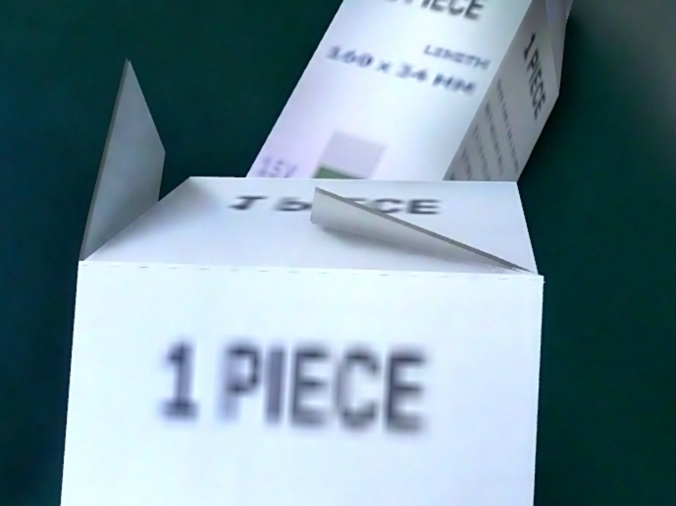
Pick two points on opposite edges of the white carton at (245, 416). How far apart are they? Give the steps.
Real size ≈ 4.1 cm
Edge pixels: (67, 404), (536, 437)
Size in pixels = √((536 - 67)² + (437 - 404)²) = 470 px
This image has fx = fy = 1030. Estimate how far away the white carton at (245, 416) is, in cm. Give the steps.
Distance from the camera = focal length · real size / size in pixels = 1030 · 4.1 / 470 = 9.0 cm
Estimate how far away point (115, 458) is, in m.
0.093
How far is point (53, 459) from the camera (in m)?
0.263
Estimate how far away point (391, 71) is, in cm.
23.1
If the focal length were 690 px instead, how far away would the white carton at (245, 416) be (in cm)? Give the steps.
Distance from the camera = focal length · real size / size in pixels = 690 · 4.1 / 470 = 6.0 cm
